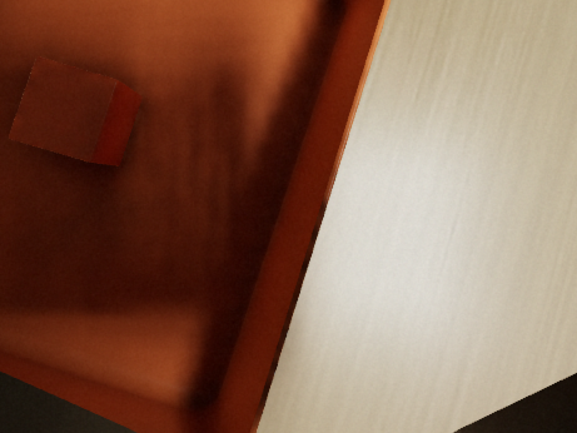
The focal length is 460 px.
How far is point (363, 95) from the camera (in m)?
0.197
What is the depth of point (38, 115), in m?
0.158
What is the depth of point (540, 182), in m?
0.198
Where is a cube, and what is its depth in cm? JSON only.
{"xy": [50, 119], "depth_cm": 15.8}
